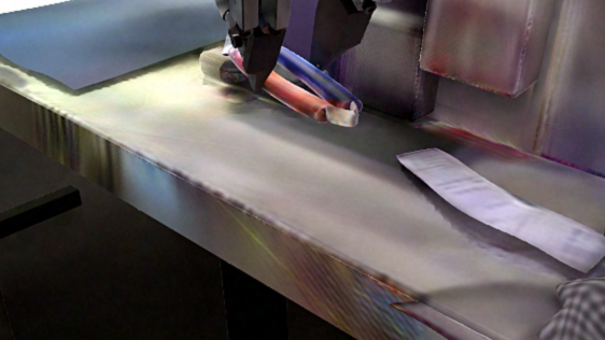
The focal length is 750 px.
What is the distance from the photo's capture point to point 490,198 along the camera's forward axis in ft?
1.10

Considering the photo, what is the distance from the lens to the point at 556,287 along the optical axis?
0.29 meters

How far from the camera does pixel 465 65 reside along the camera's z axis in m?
0.39

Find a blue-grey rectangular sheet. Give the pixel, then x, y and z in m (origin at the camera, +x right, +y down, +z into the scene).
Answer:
(135, 16), at (-0.137, -0.127, 0.636)

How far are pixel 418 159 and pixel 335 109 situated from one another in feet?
0.33

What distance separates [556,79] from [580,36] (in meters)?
0.03

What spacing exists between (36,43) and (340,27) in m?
0.34

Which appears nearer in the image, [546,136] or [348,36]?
[348,36]

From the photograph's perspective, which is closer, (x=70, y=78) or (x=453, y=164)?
(x=453, y=164)

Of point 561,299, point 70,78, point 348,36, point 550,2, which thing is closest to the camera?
point 561,299

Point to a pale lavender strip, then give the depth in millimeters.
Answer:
(561, 229), 315 millimeters

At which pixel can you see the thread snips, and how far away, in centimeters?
(333, 107), 29.8 centimeters

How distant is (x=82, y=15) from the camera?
0.64m

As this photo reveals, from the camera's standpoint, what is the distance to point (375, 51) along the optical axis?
0.44 metres

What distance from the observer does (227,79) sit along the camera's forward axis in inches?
18.37

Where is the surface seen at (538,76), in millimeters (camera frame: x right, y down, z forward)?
(124, -49, 384)

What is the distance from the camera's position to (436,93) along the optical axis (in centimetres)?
43.6

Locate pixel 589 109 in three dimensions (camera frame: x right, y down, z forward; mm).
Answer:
(145, -31, 367)

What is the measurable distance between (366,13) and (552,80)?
0.454 ft

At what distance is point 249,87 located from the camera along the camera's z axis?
1.575 feet
